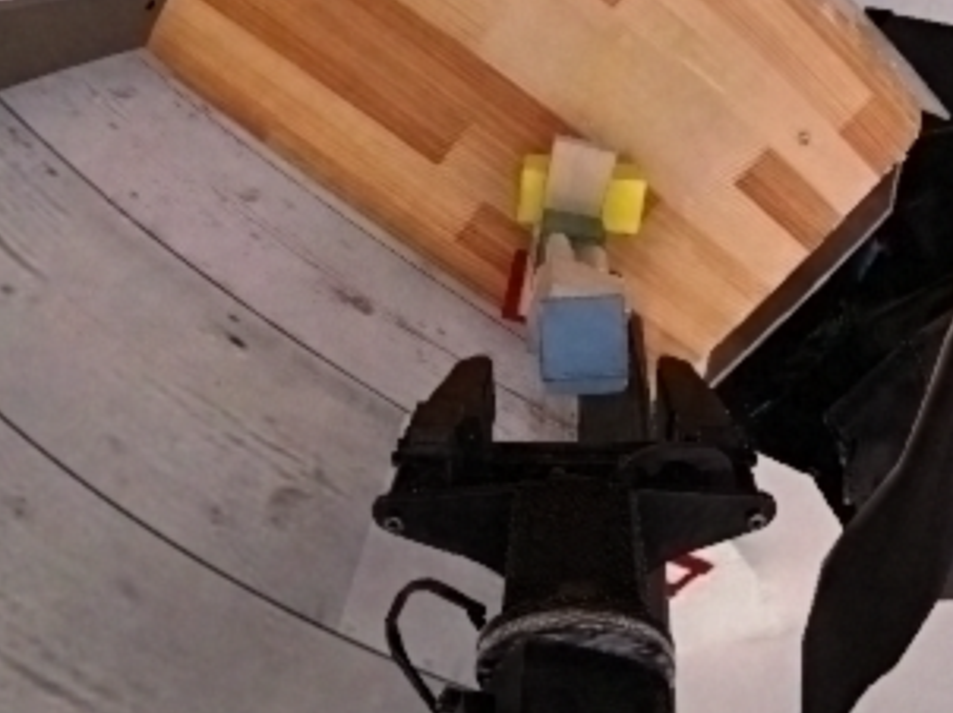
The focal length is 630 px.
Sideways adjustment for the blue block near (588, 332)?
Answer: I'd say 0.5 cm to the right.
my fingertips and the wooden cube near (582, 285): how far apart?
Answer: Approximately 3.5 cm.
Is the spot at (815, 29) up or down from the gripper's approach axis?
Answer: In the gripper's frame, the vertical direction toward the spot at (815, 29) is up.
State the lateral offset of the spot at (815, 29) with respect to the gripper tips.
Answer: Best guess: 12.3 cm to the right.
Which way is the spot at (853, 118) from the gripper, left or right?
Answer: From what I can see, right.
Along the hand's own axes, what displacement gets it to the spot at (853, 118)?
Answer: Shift 15.0 cm to the right, 7.7 cm up and 13.7 cm forward.
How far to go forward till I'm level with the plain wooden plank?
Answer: 9.8 cm in the pointing direction.
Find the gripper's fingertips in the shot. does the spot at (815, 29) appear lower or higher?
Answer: The spot at (815, 29) is higher in the shot.
